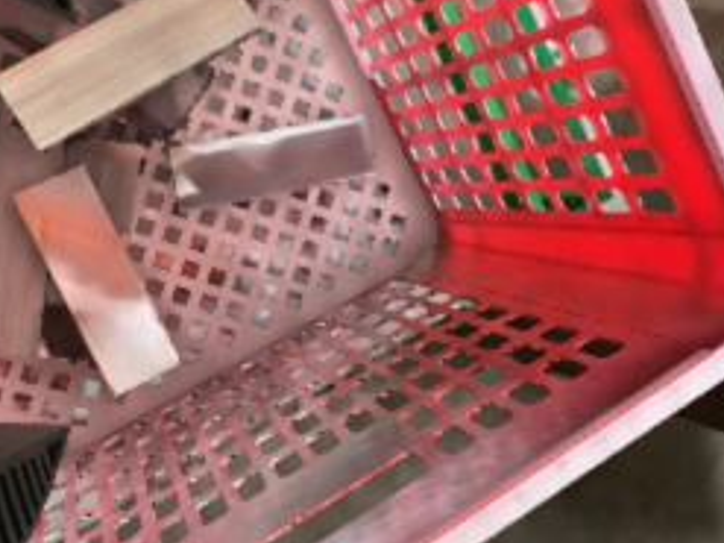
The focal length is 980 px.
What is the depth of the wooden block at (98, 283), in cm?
63.6
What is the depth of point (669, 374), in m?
0.394
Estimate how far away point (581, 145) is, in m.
0.499
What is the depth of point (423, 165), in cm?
73.4
